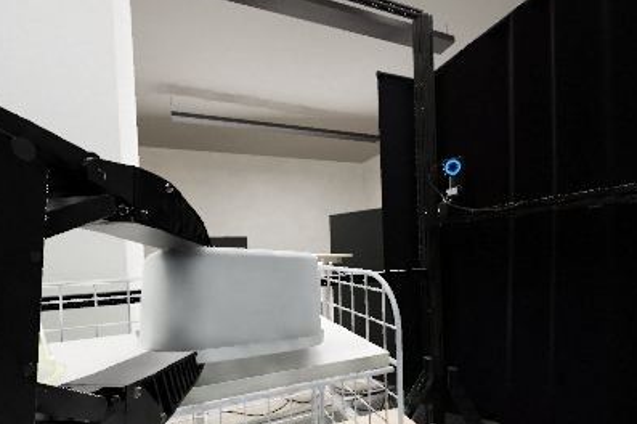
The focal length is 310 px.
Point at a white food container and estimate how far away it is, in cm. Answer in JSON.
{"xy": [182, 310], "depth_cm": 16.1}
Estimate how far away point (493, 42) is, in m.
1.129
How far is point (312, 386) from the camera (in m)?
0.193
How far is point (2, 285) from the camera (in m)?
0.063
